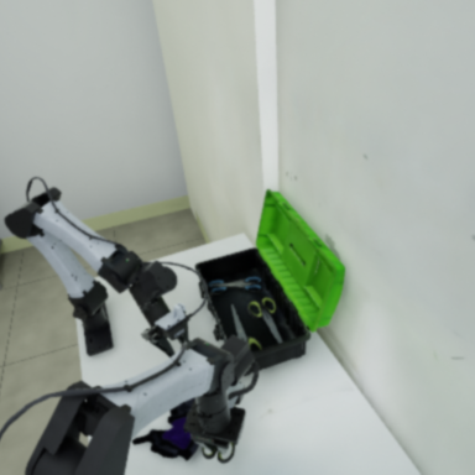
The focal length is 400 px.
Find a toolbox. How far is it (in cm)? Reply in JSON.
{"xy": [273, 259], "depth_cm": 118.5}
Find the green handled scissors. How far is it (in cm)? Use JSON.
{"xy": [262, 306], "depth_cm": 114.4}
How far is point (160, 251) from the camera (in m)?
2.574
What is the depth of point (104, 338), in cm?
109.7
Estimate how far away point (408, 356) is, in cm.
73.4
